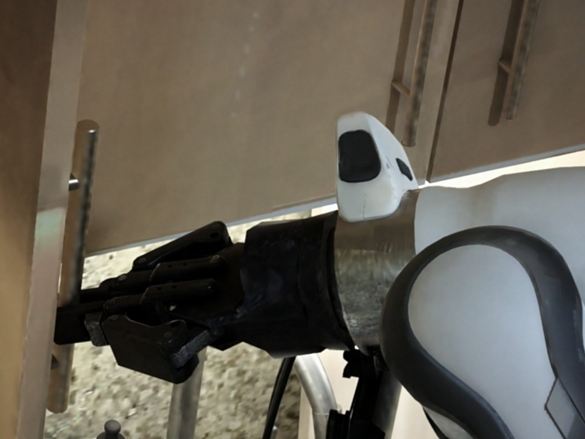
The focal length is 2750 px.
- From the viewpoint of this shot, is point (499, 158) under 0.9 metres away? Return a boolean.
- false
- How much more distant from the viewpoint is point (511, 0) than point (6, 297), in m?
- About 0.39 metres further away.
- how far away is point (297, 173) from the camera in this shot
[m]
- Point (297, 173) sits about 1.89 metres away.
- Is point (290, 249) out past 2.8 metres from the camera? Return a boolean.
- false
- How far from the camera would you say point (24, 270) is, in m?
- It's roughly 1.49 metres from the lens.
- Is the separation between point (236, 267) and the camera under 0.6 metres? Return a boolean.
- false
